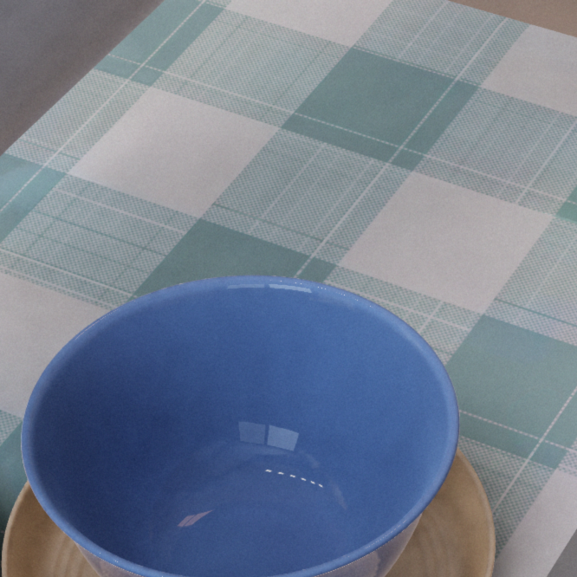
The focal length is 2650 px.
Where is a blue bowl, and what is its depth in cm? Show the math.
Pixel: (268, 504)
Edge pixels: (21, 449), (457, 449)
Apparent size = 457 - 21 = 436 px
Real size ~ 16.8 cm
Distance from the camera = focal length * real size / apparent size = 2650 * 16.8 / 436 = 102.1 cm
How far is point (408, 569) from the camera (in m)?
1.089
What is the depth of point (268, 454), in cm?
111.4
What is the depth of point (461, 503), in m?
1.101
